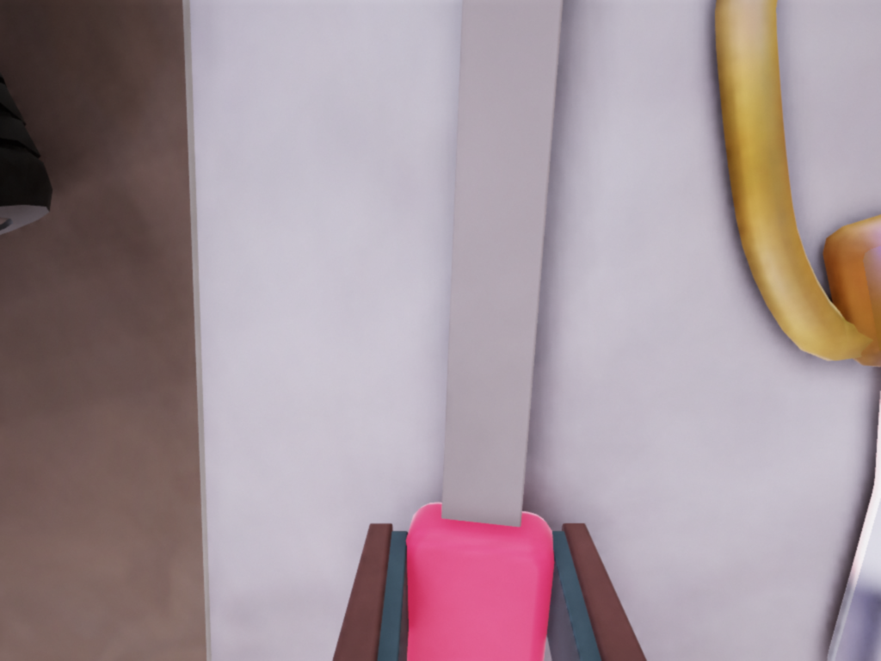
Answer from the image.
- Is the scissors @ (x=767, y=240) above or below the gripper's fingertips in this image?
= above
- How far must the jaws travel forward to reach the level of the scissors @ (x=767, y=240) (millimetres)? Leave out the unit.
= 11
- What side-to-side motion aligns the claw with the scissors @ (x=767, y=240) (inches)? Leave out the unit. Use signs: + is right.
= 1.9
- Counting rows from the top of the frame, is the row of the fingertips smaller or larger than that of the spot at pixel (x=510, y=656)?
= smaller
